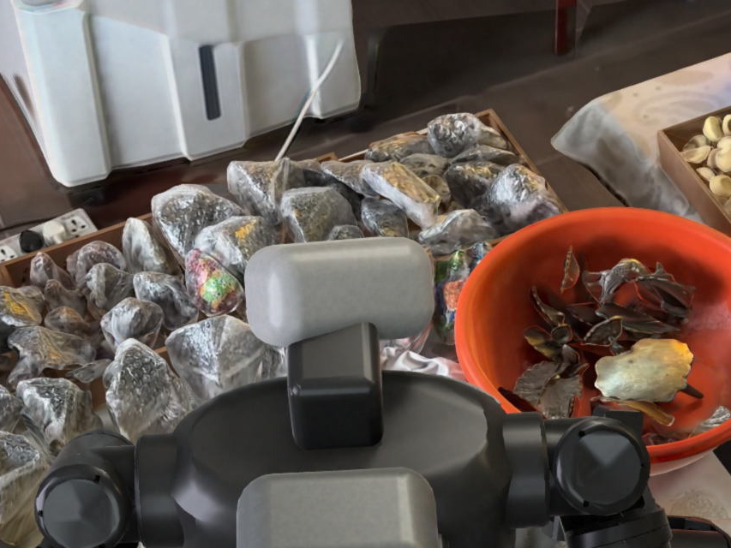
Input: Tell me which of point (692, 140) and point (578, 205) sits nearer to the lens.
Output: point (692, 140)
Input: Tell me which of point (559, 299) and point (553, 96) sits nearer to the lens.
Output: point (559, 299)
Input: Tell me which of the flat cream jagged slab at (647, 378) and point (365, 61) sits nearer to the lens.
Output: flat cream jagged slab at (647, 378)
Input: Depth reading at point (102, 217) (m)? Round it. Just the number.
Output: 4.1
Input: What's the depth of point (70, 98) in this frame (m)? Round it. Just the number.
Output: 3.9
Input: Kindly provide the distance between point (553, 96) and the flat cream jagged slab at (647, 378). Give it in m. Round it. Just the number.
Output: 1.6
